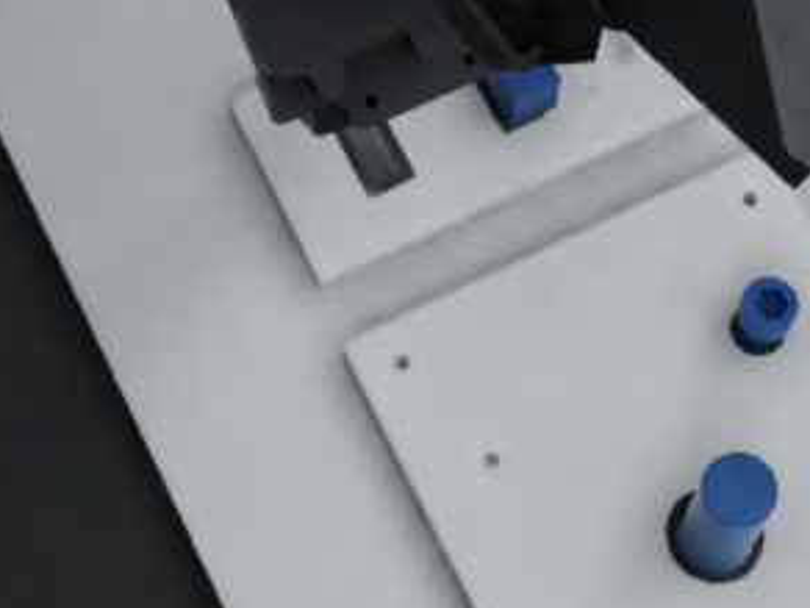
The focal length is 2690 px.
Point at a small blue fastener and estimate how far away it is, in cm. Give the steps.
Position in the image: (769, 295)
Edges: (768, 278), (768, 346)
Size in the image = 346 - 278 = 68 px
Actual size ≈ 1.5 cm
Depth = focal length · actual size / size in the image = 2690 · 1.5 / 68 = 59.3 cm
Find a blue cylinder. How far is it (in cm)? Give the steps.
Position in the image: (717, 526)
Edges: (694, 495), (762, 530)
Size in the image = √((762 - 694)² + (530 - 495)²) = 76 px
Actual size ≈ 1.7 cm
Depth = focal length · actual size / size in the image = 2690 · 1.7 / 76 = 60.2 cm
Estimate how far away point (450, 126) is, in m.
0.630
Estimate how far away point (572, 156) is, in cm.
62.9
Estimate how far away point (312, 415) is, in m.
0.611
